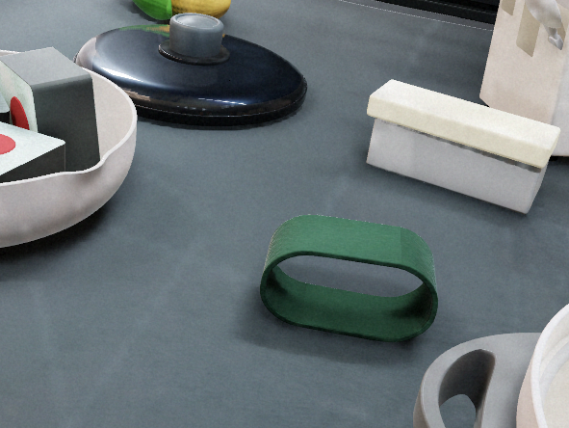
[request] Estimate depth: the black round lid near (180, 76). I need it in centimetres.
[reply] 37.5
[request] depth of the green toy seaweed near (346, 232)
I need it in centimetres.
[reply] 24.5
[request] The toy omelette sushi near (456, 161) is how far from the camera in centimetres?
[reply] 33.5
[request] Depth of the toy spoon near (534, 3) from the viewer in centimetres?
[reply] 34.7
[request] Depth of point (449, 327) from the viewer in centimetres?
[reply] 25.9
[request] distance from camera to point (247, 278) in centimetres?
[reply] 26.7
